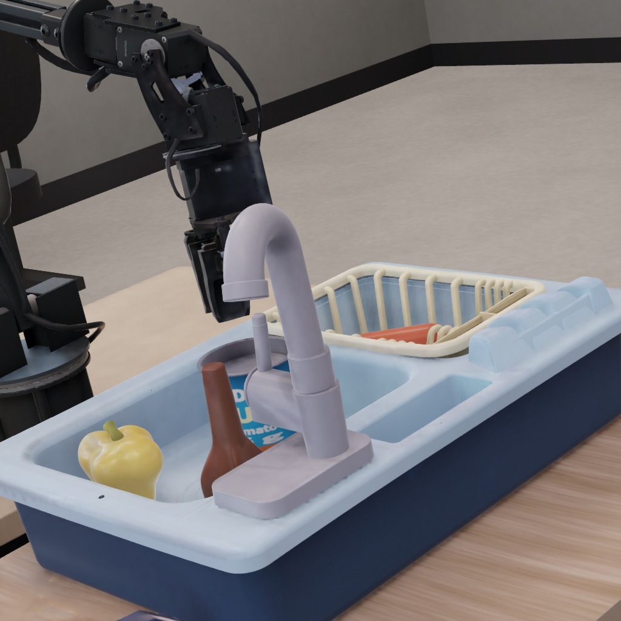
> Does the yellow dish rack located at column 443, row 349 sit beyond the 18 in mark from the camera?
Yes
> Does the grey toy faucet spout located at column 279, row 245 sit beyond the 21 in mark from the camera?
Yes
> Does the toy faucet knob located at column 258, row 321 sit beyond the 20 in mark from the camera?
Yes
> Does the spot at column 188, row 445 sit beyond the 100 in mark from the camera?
No
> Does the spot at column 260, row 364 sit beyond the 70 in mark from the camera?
No
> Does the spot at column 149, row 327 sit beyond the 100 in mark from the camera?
No
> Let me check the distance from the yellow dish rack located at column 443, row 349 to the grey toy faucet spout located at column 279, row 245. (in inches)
8.5
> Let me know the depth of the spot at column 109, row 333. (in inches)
58.5
